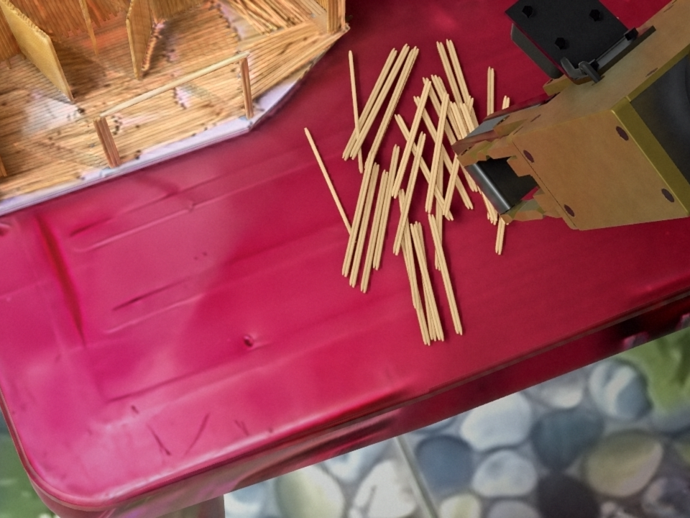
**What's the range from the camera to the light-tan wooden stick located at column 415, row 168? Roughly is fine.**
84 cm

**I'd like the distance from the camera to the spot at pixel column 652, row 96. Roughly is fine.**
57 cm

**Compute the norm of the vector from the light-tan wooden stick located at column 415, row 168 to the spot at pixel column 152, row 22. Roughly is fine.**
13 cm

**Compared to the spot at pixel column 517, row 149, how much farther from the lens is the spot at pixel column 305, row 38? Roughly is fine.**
21 cm

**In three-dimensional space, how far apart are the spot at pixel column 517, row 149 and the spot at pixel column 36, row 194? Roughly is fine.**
27 cm

